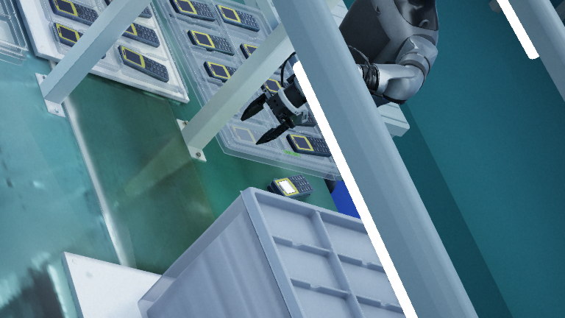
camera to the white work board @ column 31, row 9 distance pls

4.06 m

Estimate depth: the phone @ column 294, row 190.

4.24 m

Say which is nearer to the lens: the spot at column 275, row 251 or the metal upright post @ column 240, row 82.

the spot at column 275, row 251

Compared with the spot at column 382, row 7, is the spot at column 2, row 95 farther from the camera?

no

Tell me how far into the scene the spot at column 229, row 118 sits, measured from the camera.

4.11 m

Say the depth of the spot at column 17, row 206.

3.60 m

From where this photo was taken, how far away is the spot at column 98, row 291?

3.56 m

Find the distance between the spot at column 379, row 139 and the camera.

2.98 m

